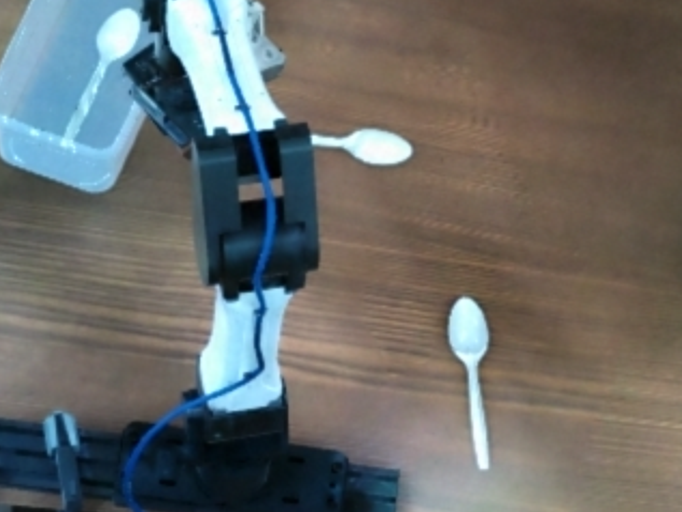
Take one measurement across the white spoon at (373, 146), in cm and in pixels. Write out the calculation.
Physical size ≈ 8.1 cm
Endpoints: (324, 146), (408, 146)
Size in the image = 408 - 324 = 84 px
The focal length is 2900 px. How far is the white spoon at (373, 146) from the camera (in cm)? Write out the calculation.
Distance = focal length × physical size / size in the image = 2900 × 8.1 / 84 = 279.6 cm
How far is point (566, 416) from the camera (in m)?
2.716
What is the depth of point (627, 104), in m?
2.884
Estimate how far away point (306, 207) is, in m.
2.267
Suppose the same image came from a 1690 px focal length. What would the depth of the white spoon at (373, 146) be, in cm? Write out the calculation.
Distance = focal length × physical size / size in the image = 1690 × 8.1 / 84 = 163.0 cm
